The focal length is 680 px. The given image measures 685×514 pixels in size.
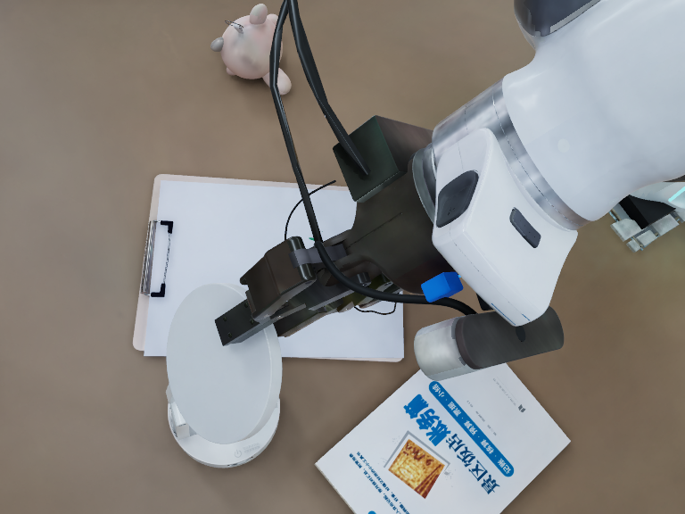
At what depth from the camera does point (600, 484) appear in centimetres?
76.8

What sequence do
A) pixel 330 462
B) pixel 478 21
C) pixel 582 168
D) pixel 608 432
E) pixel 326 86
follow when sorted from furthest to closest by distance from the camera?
1. pixel 478 21
2. pixel 326 86
3. pixel 608 432
4. pixel 330 462
5. pixel 582 168

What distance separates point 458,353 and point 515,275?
0.05m

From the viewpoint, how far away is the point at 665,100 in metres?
0.28

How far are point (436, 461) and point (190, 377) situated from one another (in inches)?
13.32

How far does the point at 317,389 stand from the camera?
0.77m

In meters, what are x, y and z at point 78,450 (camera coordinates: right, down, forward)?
(-0.278, 0.203, 0.719)

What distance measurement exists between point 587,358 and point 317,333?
1.067 feet

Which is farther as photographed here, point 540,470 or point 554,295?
point 554,295

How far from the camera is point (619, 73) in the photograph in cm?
29.1

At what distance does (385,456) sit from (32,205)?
1.647ft

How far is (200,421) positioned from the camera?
51.0cm

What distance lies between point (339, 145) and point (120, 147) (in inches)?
21.19

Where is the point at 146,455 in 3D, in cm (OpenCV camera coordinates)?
(-20.8, 21.0, 72.4)

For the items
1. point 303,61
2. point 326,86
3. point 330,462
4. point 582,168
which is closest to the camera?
point 582,168

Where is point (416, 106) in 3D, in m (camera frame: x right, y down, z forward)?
(0.099, -0.202, 0.920)

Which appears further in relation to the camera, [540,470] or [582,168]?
[540,470]

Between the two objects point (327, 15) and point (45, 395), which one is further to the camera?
point (327, 15)

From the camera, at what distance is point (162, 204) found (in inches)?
32.39

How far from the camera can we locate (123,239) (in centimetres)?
80.7

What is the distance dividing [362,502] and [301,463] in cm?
7.8

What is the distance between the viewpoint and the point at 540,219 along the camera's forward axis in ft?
1.08

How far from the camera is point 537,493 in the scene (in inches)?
29.78
